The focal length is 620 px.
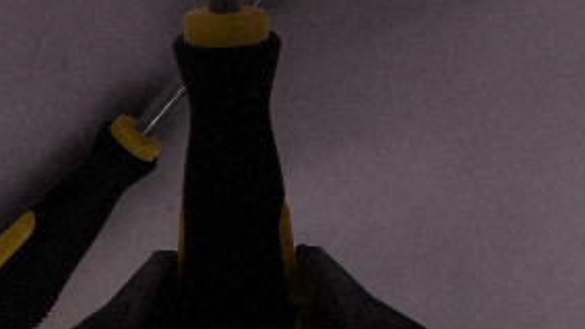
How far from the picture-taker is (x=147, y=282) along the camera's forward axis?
0.118m

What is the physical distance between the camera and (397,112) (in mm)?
205

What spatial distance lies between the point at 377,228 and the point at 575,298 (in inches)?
3.32

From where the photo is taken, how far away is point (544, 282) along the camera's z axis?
0.237 m

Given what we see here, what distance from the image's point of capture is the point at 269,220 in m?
0.128

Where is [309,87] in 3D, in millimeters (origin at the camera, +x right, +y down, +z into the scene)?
(5, -24, 198)

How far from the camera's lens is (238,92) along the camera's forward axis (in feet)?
0.380

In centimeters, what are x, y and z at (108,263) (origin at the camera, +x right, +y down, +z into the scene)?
(-6.6, 3.6, 21.6)

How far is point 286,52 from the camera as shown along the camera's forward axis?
0.193 meters

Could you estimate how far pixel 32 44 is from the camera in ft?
0.603

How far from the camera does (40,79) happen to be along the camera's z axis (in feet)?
0.618

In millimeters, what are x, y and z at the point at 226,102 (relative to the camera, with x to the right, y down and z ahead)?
(-13, -12, 117)

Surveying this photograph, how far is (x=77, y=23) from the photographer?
183mm

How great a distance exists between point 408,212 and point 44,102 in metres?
0.128
